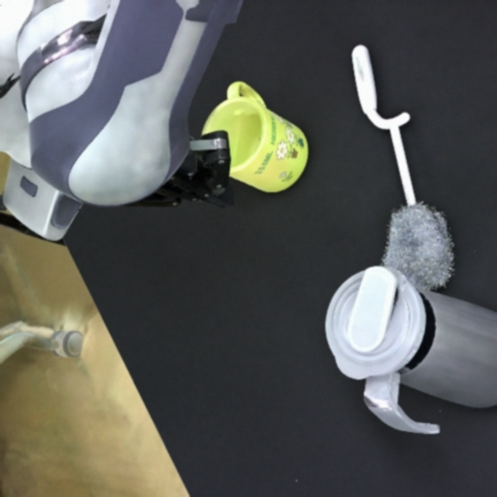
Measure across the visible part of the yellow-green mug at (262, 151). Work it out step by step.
True size: about 12.4 cm
Edges: (214, 109), (296, 180)
Apparent size = sqrt((296 - 214)^2 + (180 - 109)^2) = 108 px
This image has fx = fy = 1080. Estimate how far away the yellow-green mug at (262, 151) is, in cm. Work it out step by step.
Depth = focal length * true size / apparent size = 1080 * 12.4 / 108 = 124.0 cm
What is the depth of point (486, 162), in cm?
110.6
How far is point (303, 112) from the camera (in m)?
1.254
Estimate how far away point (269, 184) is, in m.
1.223
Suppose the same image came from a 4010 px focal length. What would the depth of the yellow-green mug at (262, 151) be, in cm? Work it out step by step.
Depth = focal length * true size / apparent size = 4010 * 12.4 / 108 = 460.4 cm
